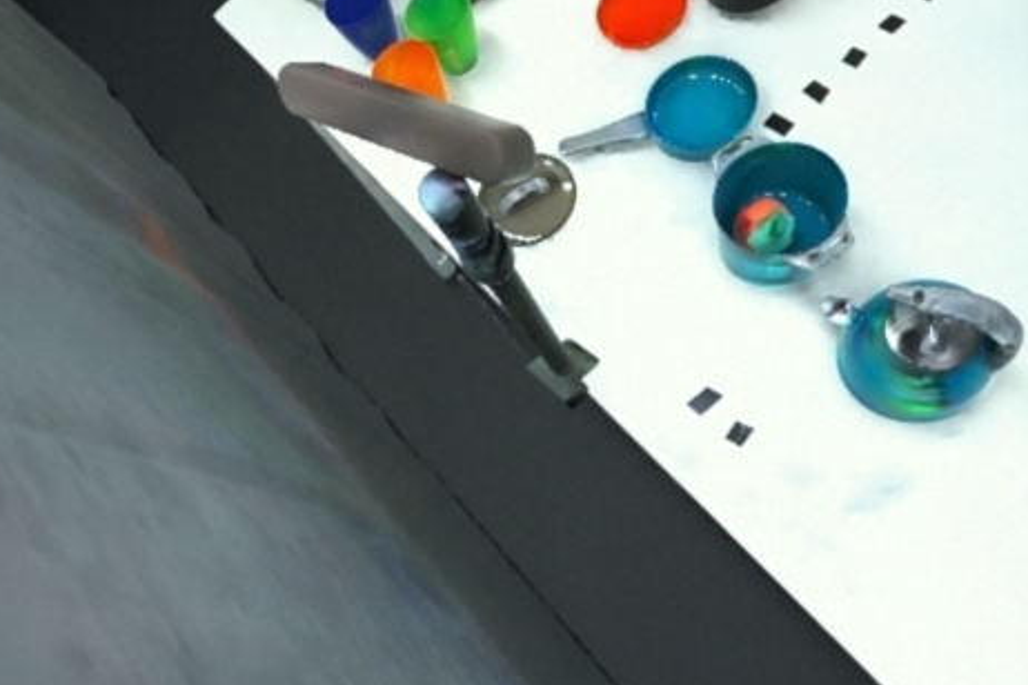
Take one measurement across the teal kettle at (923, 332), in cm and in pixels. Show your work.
Physical size ≈ 12.0 cm
Opposite edges: (913, 280), (941, 420)
Size in the image = √((941 − 913)² + (420 − 280)²) = 143 px
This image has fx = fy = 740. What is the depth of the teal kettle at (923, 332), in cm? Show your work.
Depth = focal length × physical size / size in the image = 740 × 12.0 / 143 = 62.1 cm
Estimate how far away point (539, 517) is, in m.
1.496
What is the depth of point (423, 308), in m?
1.704
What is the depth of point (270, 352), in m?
1.182
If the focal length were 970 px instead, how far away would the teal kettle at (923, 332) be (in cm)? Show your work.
Depth = focal length × physical size / size in the image = 970 × 12.0 / 143 = 81.4 cm
